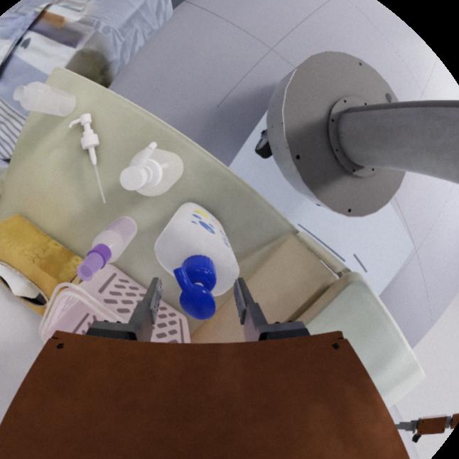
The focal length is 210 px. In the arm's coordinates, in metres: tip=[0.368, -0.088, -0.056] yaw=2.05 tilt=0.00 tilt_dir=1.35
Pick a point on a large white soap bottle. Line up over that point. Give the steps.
Large white soap bottle: at (199, 229)
Going straight down, the gripper lands at: (198, 273)
Gap right in the picture ≈ 0.001 m
Gap up in the picture ≈ 0.035 m
Picture right, in the arm's axes = (cos(yaw), sin(yaw)) = (cos(2.05), sin(2.05)) = (-0.461, 0.887)
Picture up, in the arm's axes = (-sin(yaw), cos(yaw)) = (-0.887, -0.461)
Move = gap right * picture right + gap up * picture up = 0.001 * (-0.461, 0.887) + 0.035 * (-0.887, -0.461) = (-0.032, -0.015) m
Target = tip + move = (0.368, -0.088) + (-0.032, -0.015) = (0.336, -0.103) m
Length of the move = sqrt((-0.032)^2 + (-0.015)^2) = 0.035 m
Lined up before moving (within 0.02 m)? 0.035 >= 0.02, so no
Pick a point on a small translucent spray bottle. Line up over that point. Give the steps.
Small translucent spray bottle: at (112, 234)
Going straight down, the gripper lands at: (198, 273)
Gap right in the picture ≈ -0.101 m
Gap up in the picture ≈ 0.018 m
Picture right, in the arm's axes = (cos(yaw), sin(yaw)) = (cos(2.05), sin(2.05)) = (-0.461, 0.887)
Picture up, in the arm's axes = (-sin(yaw), cos(yaw)) = (-0.887, -0.461)
Move = gap right * picture right + gap up * picture up = -0.101 * (-0.461, 0.887) + 0.018 * (-0.887, -0.461) = (0.031, -0.098) m
Target = tip + move = (0.368, -0.088) + (0.031, -0.098) = (0.399, -0.186) m
Length of the move = sqrt(0.031^2 + (-0.098)^2) = 0.103 m
Lined up before moving (within 0.02 m)? 0.103 >= 0.02, so no
